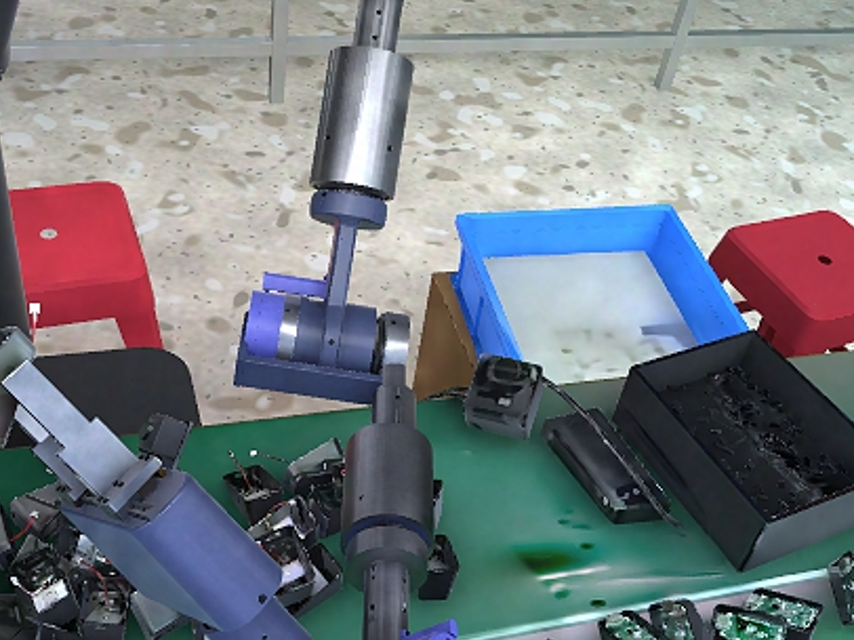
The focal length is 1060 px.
(1) Edge to edge, how wide is the big black box located at (735, 464) (cm)? Digits only.
Solution: 24.6
